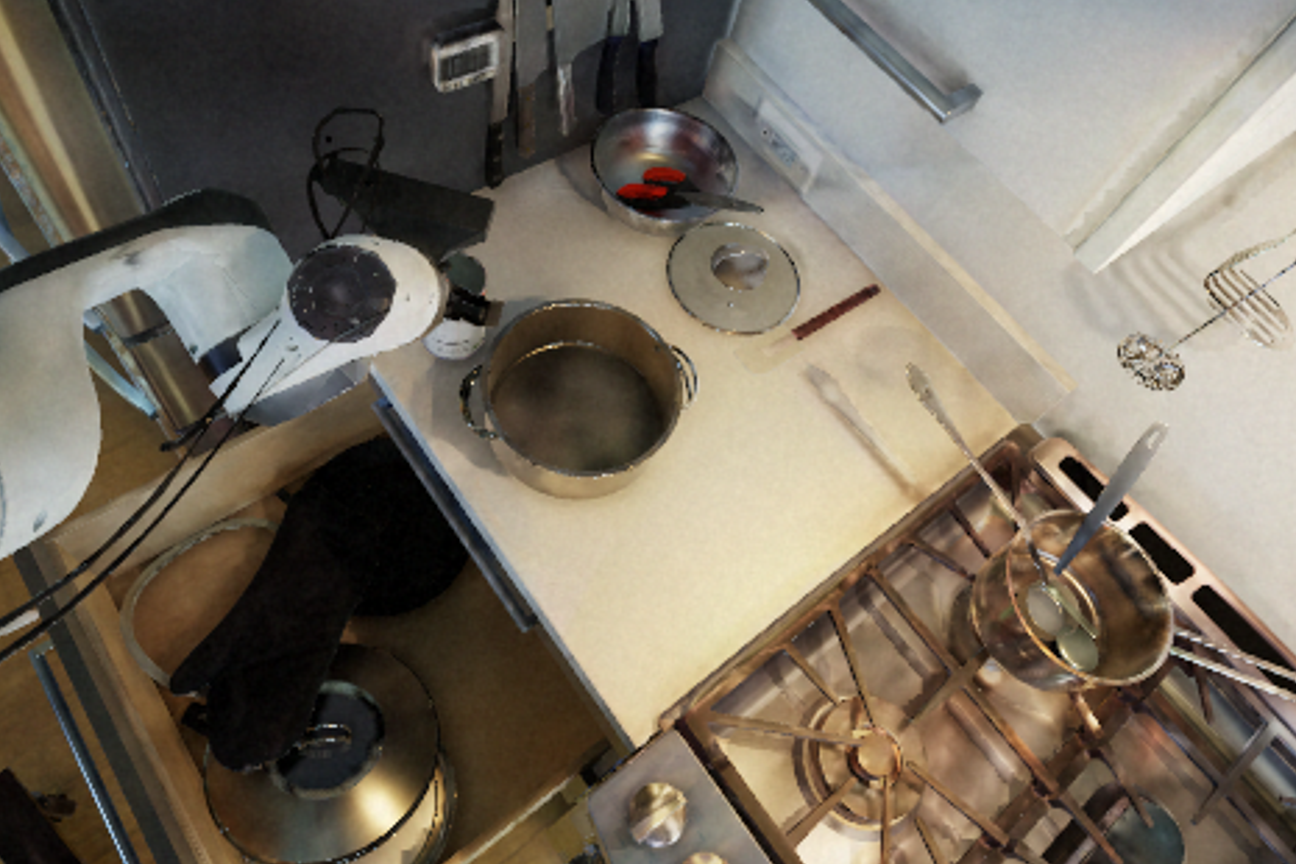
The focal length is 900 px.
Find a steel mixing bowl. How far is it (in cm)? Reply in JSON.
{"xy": [622, 165], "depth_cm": 124.4}
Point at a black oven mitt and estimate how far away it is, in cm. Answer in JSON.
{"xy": [296, 592], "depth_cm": 124.1}
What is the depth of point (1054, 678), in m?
0.87
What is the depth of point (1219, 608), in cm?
99.1
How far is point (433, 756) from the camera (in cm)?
120.3
